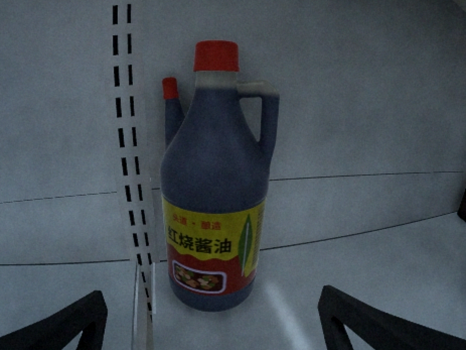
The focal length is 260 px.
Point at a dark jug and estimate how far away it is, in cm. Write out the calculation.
Pixel: (198, 217)
Endpoints: (161, 189), (267, 193)
Size in the image = sqrt((267 - 161)^2 + (193 - 189)^2) = 106 px
True size: about 7.7 cm
Depth = focal length * true size / size in the image = 260 * 7.7 / 106 = 18.9 cm
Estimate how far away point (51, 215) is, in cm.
24.1
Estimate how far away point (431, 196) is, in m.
0.350
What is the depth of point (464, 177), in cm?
35.7
